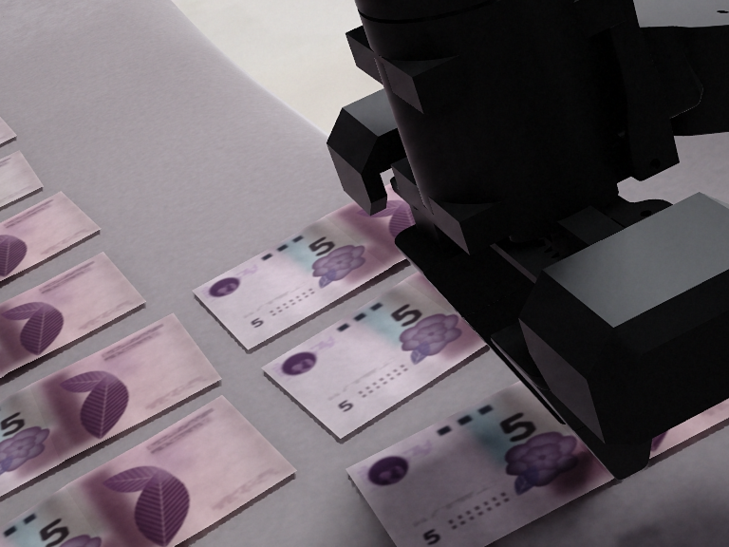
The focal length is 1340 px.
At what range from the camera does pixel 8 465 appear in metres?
0.52

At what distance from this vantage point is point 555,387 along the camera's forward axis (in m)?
0.32

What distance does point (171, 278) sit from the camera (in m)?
0.60

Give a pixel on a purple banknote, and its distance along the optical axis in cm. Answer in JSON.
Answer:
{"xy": [21, 336], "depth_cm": 59.5}

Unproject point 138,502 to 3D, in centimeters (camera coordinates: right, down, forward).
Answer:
(-8.0, 8.1, 47.4)

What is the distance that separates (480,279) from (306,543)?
107 mm

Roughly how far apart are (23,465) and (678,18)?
0.30 m

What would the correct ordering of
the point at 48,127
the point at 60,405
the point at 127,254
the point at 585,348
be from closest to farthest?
the point at 585,348
the point at 60,405
the point at 127,254
the point at 48,127

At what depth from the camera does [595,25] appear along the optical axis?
13.05 inches

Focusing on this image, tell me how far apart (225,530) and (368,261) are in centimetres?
15.1

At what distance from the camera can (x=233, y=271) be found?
1.936ft

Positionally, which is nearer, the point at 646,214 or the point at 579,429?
the point at 646,214

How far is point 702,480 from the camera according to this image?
0.41 m

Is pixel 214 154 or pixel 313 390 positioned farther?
pixel 214 154

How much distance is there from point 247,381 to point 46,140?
0.32m

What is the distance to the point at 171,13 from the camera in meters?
0.94

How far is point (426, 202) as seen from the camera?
361mm

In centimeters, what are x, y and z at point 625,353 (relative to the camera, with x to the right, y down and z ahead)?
(5.5, 1.7, 28.7)
